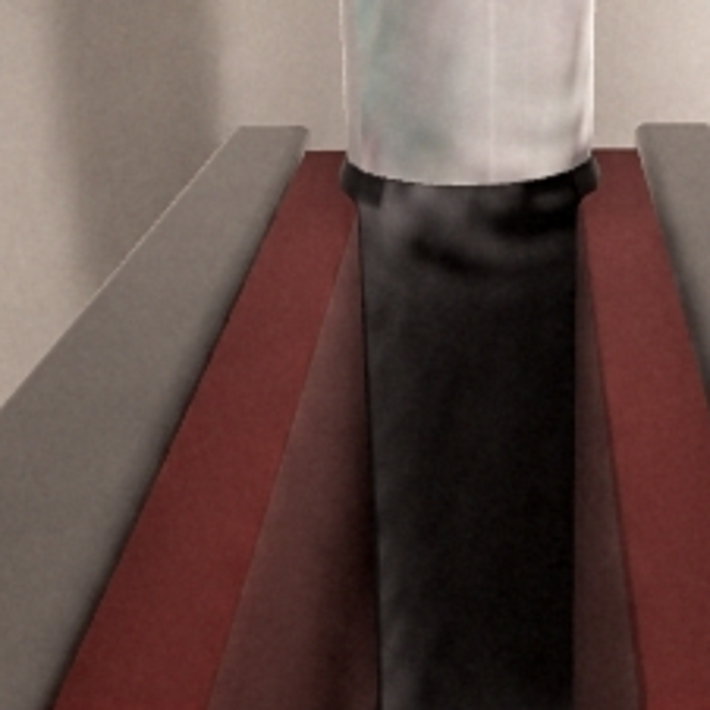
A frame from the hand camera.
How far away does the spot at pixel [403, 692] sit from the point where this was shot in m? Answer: 0.069
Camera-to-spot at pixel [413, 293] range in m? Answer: 0.061
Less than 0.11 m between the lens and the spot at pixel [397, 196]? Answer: yes
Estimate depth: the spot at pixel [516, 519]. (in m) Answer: 0.065
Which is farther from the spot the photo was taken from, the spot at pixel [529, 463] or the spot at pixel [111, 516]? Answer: spot at pixel [529, 463]
